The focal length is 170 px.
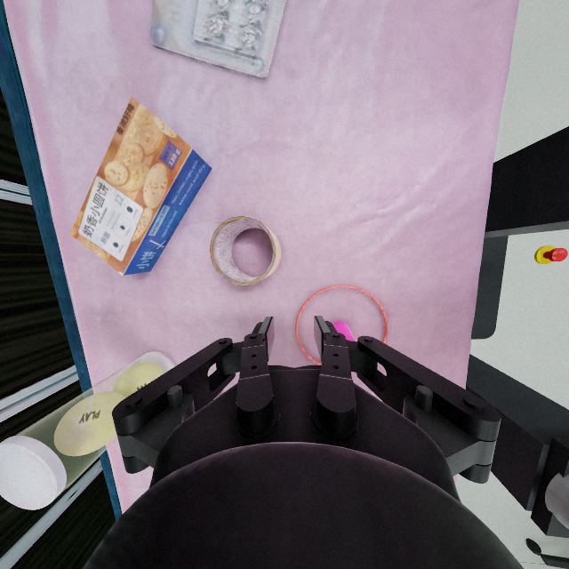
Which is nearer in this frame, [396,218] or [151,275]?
[396,218]

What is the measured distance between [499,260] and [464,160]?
2.859 feet

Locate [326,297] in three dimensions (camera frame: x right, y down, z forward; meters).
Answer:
(0.068, 0.021, 0.272)

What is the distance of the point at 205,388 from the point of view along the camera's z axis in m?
0.09

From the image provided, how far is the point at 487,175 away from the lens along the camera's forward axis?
0.747ft

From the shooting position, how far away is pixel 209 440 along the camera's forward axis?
5.1 centimetres

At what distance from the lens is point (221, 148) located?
251mm

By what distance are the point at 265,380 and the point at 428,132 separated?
349 millimetres

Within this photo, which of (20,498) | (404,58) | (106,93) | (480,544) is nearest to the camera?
(480,544)

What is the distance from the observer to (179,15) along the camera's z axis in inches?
8.92

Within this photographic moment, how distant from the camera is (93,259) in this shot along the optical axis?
0.30m

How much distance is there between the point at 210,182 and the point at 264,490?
320 mm

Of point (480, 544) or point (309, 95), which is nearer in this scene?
point (480, 544)

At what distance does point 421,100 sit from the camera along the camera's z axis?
8.70 inches

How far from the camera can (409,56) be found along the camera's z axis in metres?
0.21

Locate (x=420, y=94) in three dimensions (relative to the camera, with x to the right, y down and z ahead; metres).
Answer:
(0.176, -0.246, 0.220)

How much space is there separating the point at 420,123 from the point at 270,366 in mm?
346
